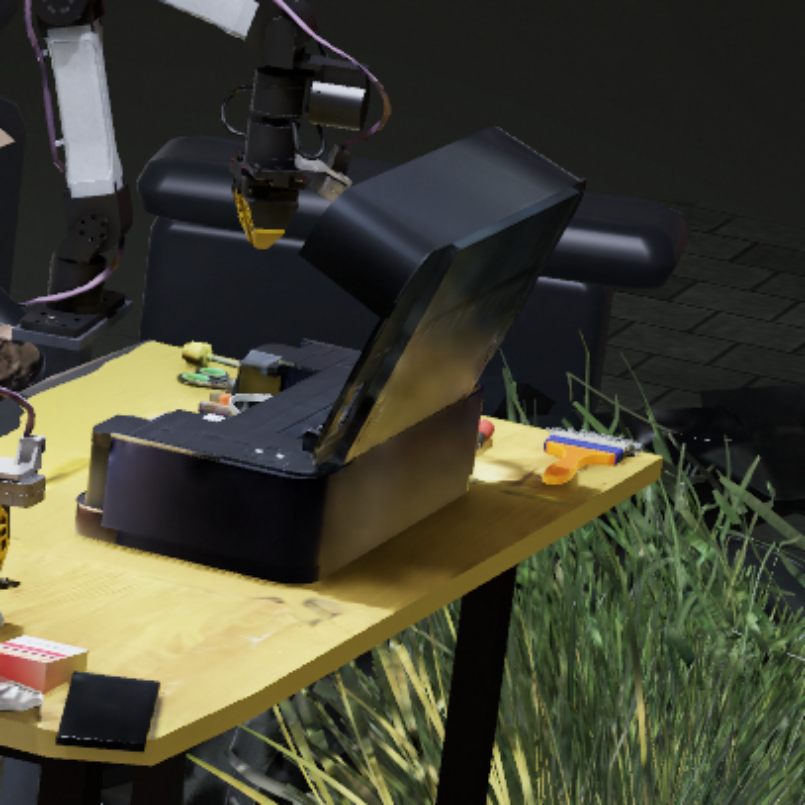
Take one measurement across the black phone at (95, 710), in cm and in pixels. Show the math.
Actual span ≈ 7.9 cm
Opposite edges: (63, 707), (152, 718)
Span in the image = √((152 − 63)² + (718 − 707)²) = 90 px
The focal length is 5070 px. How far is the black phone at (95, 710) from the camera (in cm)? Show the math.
Depth = focal length × actual span / span in the image = 5070 × 7.9 / 90 = 445.0 cm
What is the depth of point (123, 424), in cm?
501.1
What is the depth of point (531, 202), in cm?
502.9
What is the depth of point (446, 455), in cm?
519.7
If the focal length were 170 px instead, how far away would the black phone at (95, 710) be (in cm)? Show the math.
Depth = focal length × actual span / span in the image = 170 × 7.9 / 90 = 14.9 cm
